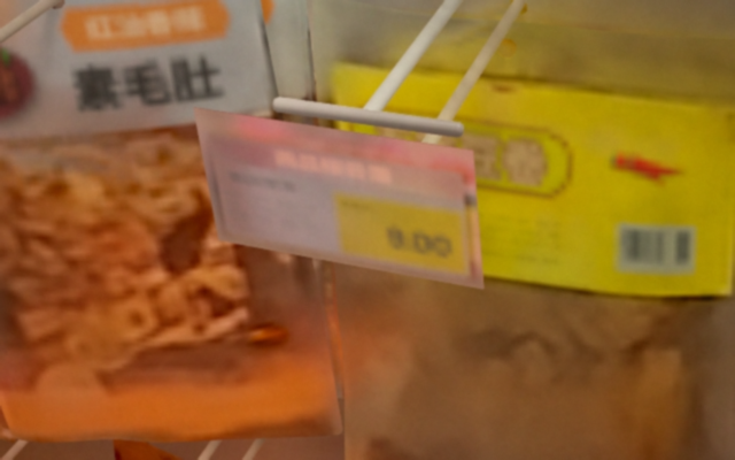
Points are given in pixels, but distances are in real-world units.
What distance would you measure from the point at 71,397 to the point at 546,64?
28.0 centimetres

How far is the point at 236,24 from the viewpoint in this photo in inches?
25.75

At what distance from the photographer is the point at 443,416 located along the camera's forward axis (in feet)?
2.350

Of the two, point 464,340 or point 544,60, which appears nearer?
point 544,60

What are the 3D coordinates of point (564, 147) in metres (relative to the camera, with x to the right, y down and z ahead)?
(0.074, -0.031, 0.628)

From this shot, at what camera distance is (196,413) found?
29.82 inches

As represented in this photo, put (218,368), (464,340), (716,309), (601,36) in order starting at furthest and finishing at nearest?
(218,368) → (464,340) → (716,309) → (601,36)

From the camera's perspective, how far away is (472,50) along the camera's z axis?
627 millimetres

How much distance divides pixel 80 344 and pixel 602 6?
0.276 metres

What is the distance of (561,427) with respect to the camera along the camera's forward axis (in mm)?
693

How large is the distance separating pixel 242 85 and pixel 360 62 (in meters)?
0.050

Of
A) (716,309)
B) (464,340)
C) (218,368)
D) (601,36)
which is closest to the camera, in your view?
(601,36)

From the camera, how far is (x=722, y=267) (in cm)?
63.4

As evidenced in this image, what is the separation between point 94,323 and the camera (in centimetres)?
73.1

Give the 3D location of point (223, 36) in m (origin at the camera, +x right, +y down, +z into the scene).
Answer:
(-0.057, -0.076, 0.657)

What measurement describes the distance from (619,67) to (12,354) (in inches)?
12.31

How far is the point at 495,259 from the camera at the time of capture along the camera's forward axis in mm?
658

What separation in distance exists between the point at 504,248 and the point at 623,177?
0.058m

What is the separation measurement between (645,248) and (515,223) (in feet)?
0.167

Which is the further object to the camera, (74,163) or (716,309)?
(74,163)

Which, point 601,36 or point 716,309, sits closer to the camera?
point 601,36

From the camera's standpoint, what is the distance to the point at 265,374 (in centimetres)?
74.0

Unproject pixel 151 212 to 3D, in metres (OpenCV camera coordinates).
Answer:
(-0.090, -0.007, 0.696)
